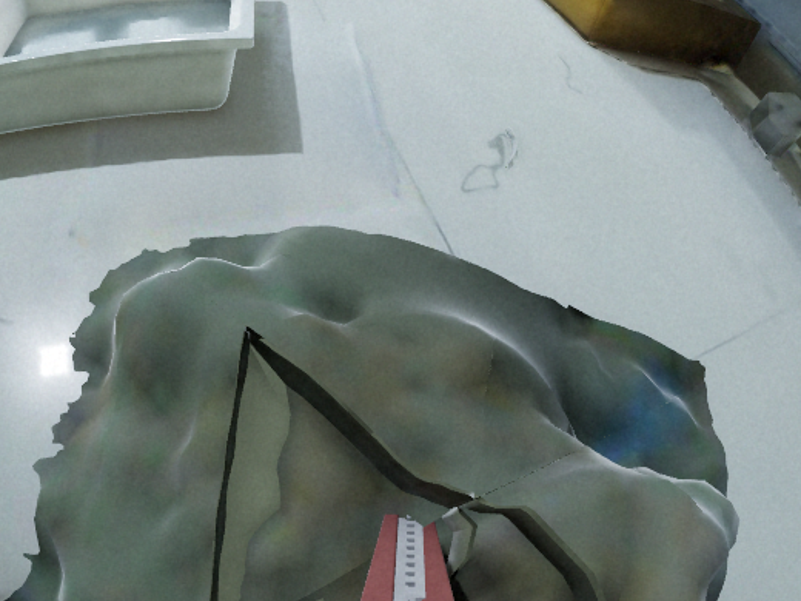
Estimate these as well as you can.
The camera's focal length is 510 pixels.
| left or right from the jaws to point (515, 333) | right |
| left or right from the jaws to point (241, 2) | left |
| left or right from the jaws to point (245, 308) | left |
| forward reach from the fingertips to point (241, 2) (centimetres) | 22.0 |
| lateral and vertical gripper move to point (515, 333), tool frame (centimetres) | right by 4.4, up by 5.1 |
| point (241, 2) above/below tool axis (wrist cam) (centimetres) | up by 30.0 |
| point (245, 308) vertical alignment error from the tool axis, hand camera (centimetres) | up by 6.4 |
